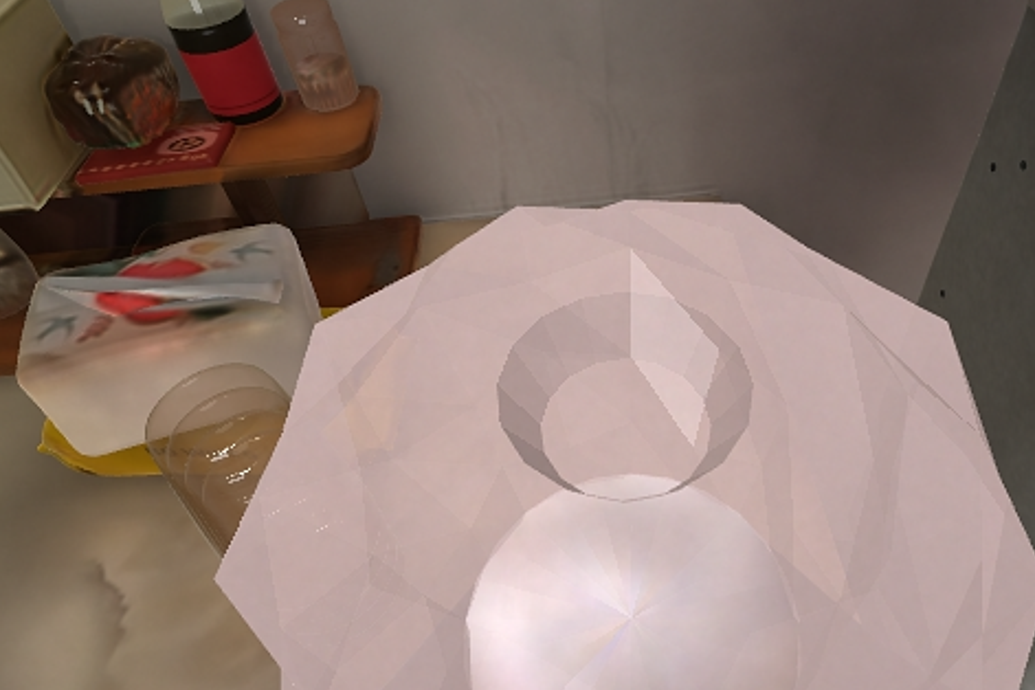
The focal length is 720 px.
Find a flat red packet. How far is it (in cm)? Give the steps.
Position in the image: (183, 152)
Opposite edges: (83, 164), (228, 143)
Size in pixels = sqrt((228 - 83)^2 + (164 - 143)^2) = 147 px
Real size ≈ 9.6 cm
Distance = focal length * real size / size in pixels = 720 * 9.6 / 147 = 47.0 cm
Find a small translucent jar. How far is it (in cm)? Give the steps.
Position in the image: (313, 64)
Opposite edges: (287, 62), (343, 44)
Size in pixels = sqrt((343 - 287)^2 + (62 - 44)^2) = 59 px
Real size ≈ 4.0 cm
Distance = focal length * real size / size in pixels = 720 * 4.0 / 59 = 48.8 cm
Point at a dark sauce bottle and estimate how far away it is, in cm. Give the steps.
Position in the image: (216, 69)
Opposite edges: (176, 43), (246, 11)
Size in pixels = sqrt((246 - 176)^2 + (43 - 11)^2) = 77 px
Real size ≈ 5.0 cm
Distance = focal length * real size / size in pixels = 720 * 5.0 / 77 = 46.8 cm
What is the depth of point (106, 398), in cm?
39.6
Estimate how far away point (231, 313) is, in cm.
40.1
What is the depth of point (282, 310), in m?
0.41
